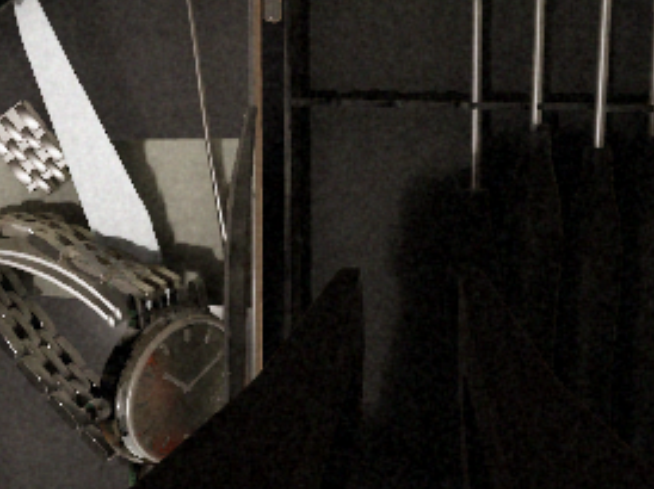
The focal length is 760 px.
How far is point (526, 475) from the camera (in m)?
0.06
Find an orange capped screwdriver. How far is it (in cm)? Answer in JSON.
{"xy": [533, 287], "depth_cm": 13.4}
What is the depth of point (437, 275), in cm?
14.6
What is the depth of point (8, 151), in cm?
14.2
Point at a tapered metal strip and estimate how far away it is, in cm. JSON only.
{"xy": [77, 122], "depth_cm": 13.6}
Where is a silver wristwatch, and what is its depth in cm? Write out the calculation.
Position in the image: (151, 358)
Edges: (23, 375), (152, 262)
Size in pixels = √((152 − 23)² + (375 − 262)²) = 171 px
Real size ≈ 3.1 cm
Distance from the camera = focal length × real size ÷ size in pixels = 760 × 3.1 ÷ 171 = 13.8 cm
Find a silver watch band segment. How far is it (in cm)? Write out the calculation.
Position in the image: (32, 161)
Edges: (2, 114), (52, 178)
Size in pixels = √((52 − 2)² + (178 − 114)²) = 81 px
Real size ≈ 1.5 cm
Distance from the camera = focal length × real size ÷ size in pixels = 760 × 1.5 ÷ 81 = 14.1 cm
